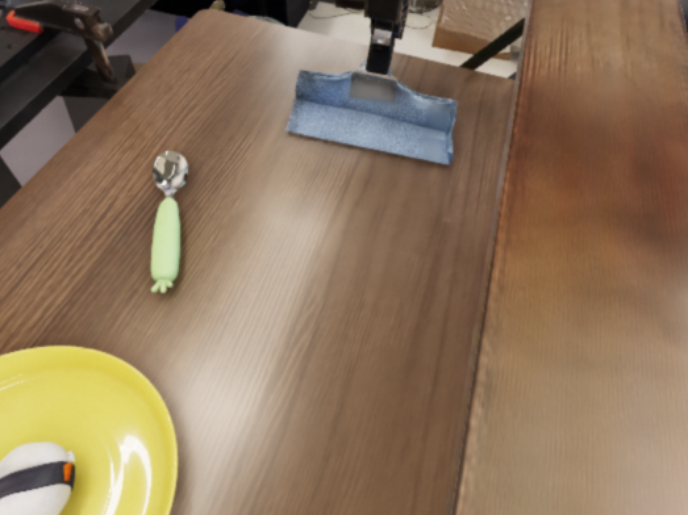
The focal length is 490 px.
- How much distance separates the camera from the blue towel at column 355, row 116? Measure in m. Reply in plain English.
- Maybe 0.510 meters.
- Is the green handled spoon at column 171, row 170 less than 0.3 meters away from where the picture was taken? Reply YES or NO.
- NO
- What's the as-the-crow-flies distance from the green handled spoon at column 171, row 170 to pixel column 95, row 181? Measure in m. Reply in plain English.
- Straight line: 0.068 meters.
